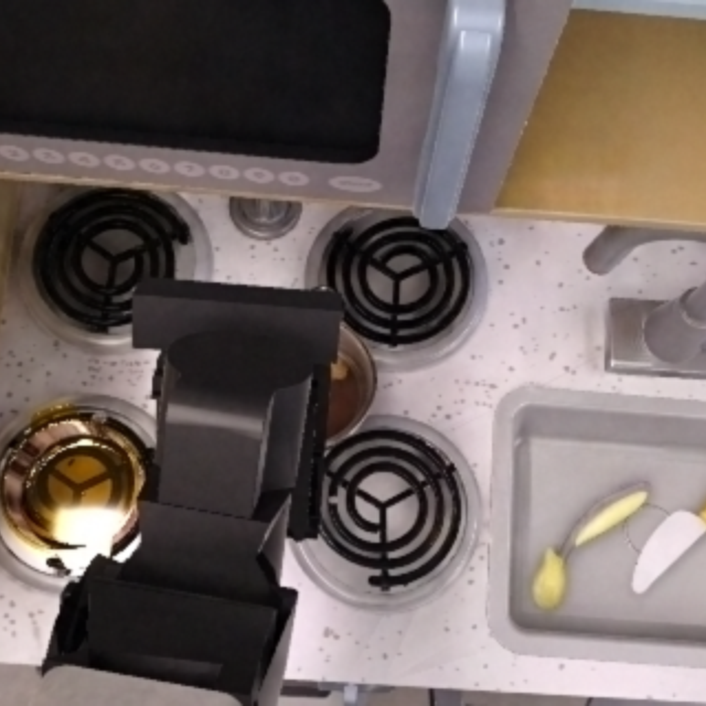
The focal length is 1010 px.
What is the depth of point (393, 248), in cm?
72.3
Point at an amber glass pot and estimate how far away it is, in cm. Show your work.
Position in the image: (71, 479)
Endpoints: (11, 451), (134, 525)
Span in pixels = √((134 − 11)² + (525 − 451)²) = 144 px
Actual span ≈ 8.8 cm
Distance from the camera = focal length × actual span / span in pixels = 1010 × 8.8 / 144 = 61.7 cm
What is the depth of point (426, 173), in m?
0.409
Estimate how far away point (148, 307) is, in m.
0.434
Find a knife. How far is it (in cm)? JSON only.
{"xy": [674, 528], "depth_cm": 76.0}
